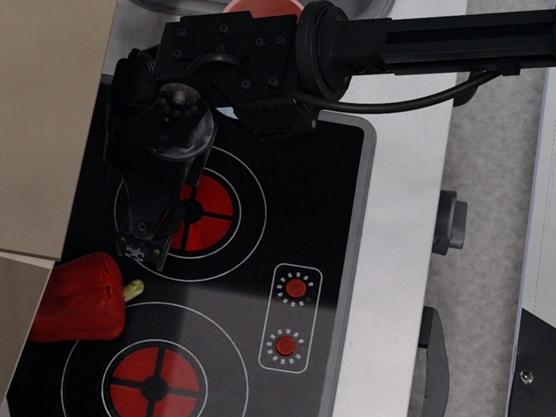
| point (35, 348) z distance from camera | 1.3 m |
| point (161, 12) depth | 1.4 m |
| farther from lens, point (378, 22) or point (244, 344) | Point (244, 344) |
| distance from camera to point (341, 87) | 1.1 m |
